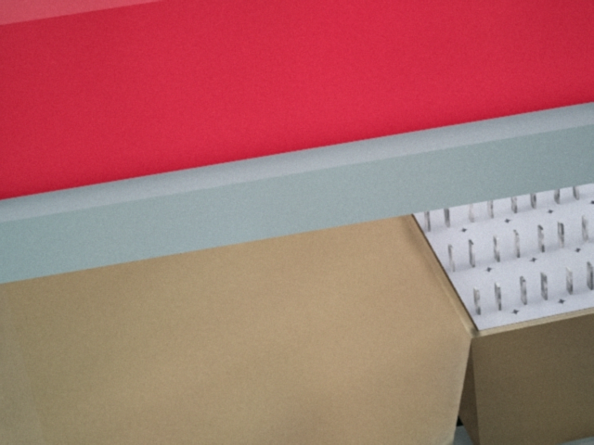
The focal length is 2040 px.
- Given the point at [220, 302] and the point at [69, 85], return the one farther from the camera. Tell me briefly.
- The point at [220, 302] is further.
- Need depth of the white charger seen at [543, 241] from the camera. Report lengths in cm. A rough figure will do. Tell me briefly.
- Its depth is about 123 centimeters.
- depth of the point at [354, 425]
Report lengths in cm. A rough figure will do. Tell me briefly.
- Its depth is about 108 centimeters.
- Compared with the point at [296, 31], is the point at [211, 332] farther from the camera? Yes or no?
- yes
